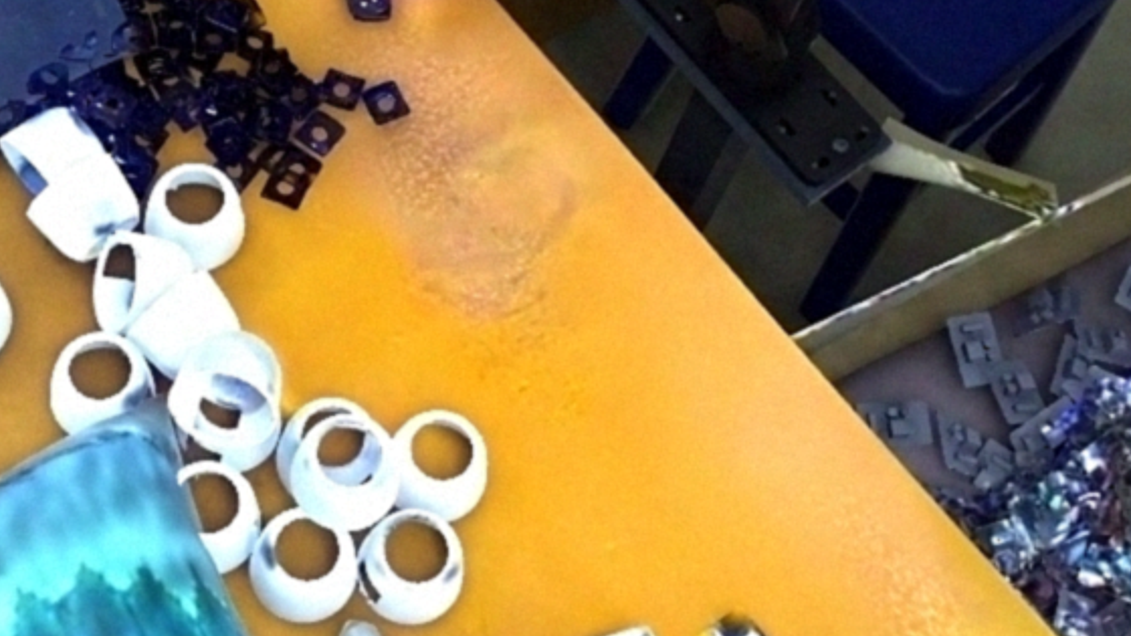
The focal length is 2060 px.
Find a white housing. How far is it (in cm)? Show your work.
Position in the image: (408, 610)
Endpoints: (409, 509), (409, 623)
Apparent span = 623 - 509 = 114 px
Actual span ≈ 7.1 cm
Distance = focal length × actual span / apparent span = 2060 × 7.1 / 114 = 128.3 cm
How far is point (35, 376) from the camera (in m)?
1.33
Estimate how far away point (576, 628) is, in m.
1.28
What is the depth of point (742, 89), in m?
1.43
